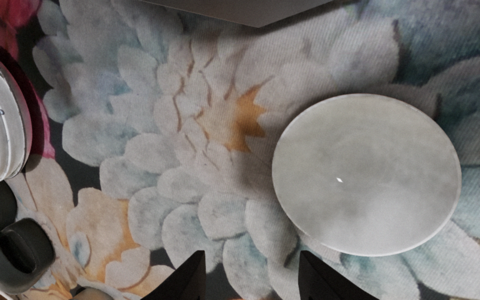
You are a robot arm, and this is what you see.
**Question:** How far in front of the tool tip does the white bowl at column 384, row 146 sit along the gripper's pointing direction, ignoring sideways offset (centimetres)? Answer in JSON.
**Answer:** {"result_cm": 11.3}

**Question:** How far in front of the tool tip does the white leaf pattern plate at column 21, row 102 sit along the gripper's pointing direction, ignoring sideways offset (centimetres)? Answer in JSON.
**Answer:** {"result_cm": 27.1}

**Question:** How far in front of the tool tip does the spot at column 454, row 208 sit along the gripper's pointing direction, ignoring sideways offset (centimetres)? Answer in JSON.
**Answer:** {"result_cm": 6.0}

